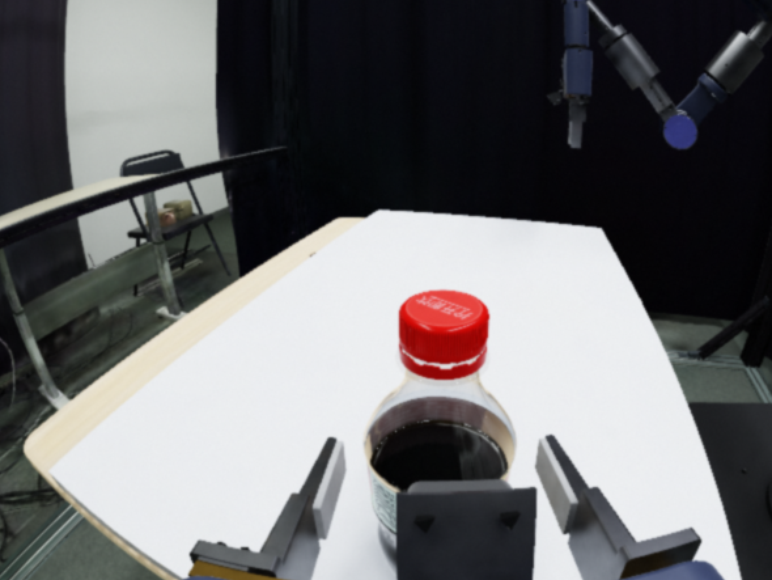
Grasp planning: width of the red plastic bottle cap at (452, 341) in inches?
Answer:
About 1.1 in, judging by the image.
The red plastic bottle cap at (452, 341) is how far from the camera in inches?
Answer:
It's about 4.6 in away.
